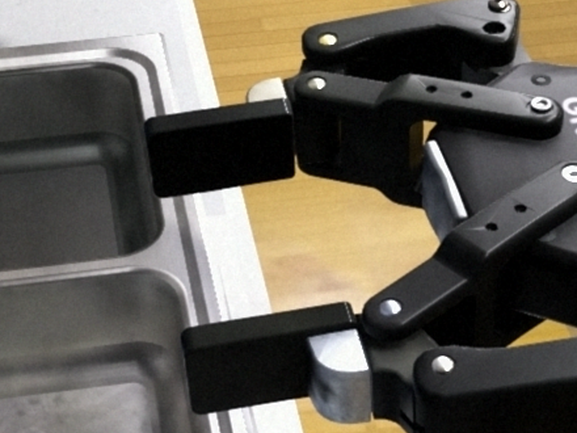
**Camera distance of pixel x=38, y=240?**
1.70 meters

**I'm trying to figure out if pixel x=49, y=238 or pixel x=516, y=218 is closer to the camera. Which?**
Pixel x=516, y=218

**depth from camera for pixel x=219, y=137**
0.37 meters

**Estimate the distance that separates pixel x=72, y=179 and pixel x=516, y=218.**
1.50 meters

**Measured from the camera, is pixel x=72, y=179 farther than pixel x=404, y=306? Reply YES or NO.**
YES

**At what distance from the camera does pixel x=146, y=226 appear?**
1.69 meters

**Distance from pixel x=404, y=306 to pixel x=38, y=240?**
1.43 meters

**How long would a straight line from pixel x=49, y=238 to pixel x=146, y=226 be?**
0.12 meters

